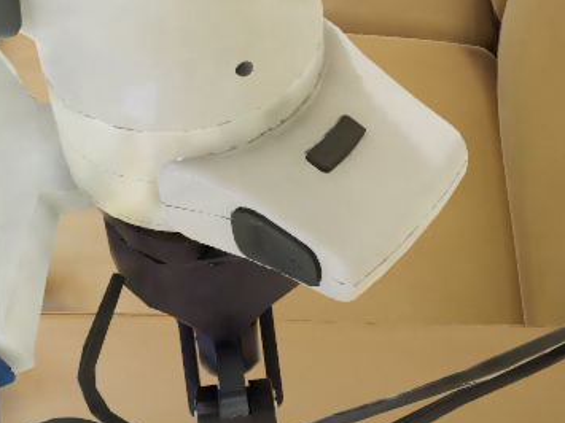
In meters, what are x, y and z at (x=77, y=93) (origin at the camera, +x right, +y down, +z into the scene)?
(-0.060, -0.035, 0.449)

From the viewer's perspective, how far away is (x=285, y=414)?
970 millimetres

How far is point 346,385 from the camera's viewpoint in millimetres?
985

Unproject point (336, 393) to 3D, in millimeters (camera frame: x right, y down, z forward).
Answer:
(35, 116, 981)

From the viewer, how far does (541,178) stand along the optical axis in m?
1.321

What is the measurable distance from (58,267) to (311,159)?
0.911 m

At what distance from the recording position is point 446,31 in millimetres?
1631

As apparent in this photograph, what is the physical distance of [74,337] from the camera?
1004mm

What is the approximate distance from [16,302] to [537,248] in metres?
0.900

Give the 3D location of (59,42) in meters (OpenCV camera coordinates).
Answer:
(-0.064, -0.049, 0.441)

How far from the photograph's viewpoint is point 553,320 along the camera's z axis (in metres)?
1.256

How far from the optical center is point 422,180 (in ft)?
1.513

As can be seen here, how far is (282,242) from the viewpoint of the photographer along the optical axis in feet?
1.486

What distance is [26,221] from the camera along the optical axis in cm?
48.5
